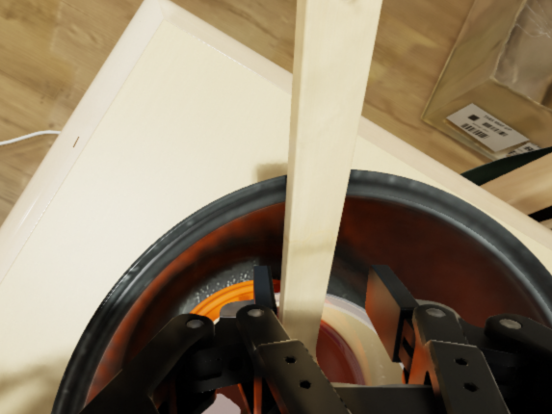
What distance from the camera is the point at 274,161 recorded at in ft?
1.08

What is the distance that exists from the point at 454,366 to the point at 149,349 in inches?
2.87

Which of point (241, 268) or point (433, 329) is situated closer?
point (433, 329)

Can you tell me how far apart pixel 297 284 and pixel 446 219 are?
2.80 inches

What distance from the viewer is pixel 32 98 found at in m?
1.01

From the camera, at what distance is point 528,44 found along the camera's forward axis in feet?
4.01

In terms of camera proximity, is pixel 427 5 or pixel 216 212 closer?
pixel 216 212

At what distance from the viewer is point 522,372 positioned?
0.412 ft

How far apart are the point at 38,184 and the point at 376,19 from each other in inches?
9.70

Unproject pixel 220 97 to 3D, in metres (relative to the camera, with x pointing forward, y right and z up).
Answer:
(0.326, -0.047, 0.084)

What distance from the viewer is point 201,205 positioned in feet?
1.00

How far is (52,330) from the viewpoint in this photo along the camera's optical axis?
0.25m

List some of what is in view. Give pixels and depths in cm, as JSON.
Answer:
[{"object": "wooden spatula", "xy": [316, 195], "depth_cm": 16.4}, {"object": "brown carton", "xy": [507, 53], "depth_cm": 122.4}]

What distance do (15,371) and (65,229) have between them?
102mm

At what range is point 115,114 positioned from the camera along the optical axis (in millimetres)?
298

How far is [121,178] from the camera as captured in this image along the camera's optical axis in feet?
0.95

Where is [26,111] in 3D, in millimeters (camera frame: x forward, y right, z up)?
(1003, -653, 247)

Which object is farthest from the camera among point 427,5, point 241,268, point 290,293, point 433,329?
point 427,5
